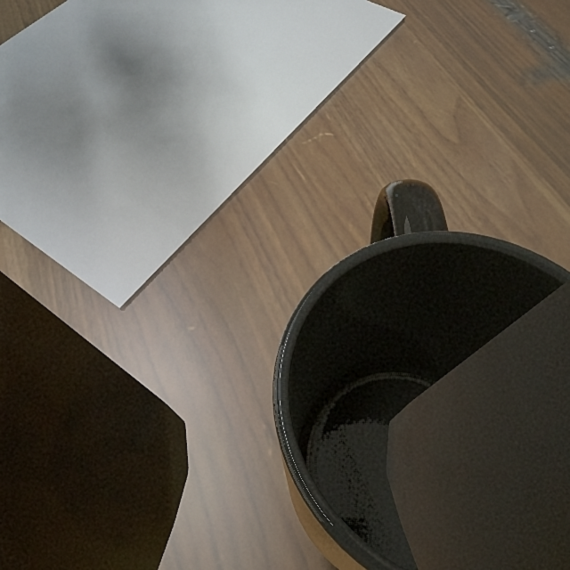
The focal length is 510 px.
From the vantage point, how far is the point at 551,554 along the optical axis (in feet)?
0.14

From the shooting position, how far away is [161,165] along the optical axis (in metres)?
0.29

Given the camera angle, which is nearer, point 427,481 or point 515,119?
point 427,481

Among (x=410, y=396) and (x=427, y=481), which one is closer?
(x=427, y=481)

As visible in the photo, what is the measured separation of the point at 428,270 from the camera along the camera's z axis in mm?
155

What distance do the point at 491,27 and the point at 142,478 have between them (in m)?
0.38

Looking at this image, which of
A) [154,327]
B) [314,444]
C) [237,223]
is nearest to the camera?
[314,444]

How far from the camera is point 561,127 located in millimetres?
302

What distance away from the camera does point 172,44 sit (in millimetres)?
348

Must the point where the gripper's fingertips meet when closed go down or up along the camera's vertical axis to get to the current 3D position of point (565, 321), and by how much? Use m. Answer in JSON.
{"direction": "up", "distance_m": 0.028}

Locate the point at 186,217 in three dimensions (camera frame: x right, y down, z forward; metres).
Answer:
(-0.053, -0.036, 0.276)

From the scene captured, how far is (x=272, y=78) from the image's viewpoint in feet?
1.07

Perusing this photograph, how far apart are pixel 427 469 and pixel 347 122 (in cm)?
26.8

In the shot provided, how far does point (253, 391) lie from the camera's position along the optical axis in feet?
0.76

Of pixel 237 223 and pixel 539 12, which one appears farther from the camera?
pixel 539 12

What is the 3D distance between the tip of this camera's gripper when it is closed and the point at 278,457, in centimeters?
12.3

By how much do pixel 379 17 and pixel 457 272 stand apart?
271mm

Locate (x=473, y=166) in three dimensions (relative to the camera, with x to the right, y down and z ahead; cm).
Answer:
(10.7, -6.7, 29.0)

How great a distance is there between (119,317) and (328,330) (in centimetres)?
13.0

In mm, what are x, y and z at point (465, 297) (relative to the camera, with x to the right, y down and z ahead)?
(58, 4, 165)

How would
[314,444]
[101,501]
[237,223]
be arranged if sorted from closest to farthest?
[101,501] < [314,444] < [237,223]

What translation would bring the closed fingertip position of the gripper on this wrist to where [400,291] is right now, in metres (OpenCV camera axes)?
(0.037, -0.029, 0.065)

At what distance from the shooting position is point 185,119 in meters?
0.31

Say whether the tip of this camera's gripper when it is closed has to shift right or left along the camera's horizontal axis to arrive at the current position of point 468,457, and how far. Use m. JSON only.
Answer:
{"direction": "right", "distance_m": 0.021}

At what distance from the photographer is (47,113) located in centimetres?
31.9

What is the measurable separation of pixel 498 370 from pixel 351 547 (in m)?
0.07

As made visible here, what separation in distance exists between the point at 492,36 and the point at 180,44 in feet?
0.69
